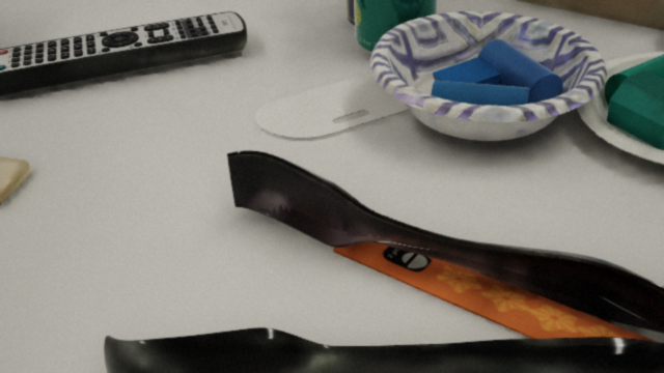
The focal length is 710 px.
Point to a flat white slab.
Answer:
[320, 104]

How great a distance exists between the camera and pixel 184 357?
269 mm

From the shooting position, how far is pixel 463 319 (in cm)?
32.9

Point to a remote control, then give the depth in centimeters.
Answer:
[177,37], 56.4 centimeters

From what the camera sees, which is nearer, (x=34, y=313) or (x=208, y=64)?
(x=34, y=313)

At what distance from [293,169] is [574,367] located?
0.570 ft

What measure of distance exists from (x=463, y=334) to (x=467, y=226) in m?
0.078

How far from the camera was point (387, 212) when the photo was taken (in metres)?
0.398

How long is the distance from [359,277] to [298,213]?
2.19 inches

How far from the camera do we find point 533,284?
0.332 metres

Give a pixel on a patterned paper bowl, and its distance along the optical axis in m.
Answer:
(450, 39), 0.519 m

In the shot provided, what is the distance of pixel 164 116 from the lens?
19.91 inches

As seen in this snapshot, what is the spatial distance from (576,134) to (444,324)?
19.0 cm

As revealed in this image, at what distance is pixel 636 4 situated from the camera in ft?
1.880

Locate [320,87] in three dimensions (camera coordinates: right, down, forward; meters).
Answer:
(-0.009, -0.073, 0.523)

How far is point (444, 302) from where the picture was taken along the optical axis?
339mm

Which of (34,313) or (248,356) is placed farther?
(34,313)

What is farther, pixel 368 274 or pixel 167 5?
pixel 167 5

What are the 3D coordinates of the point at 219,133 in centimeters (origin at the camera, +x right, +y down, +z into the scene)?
(-7.6, -3.6, 48.2)

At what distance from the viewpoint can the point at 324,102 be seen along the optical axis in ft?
1.662
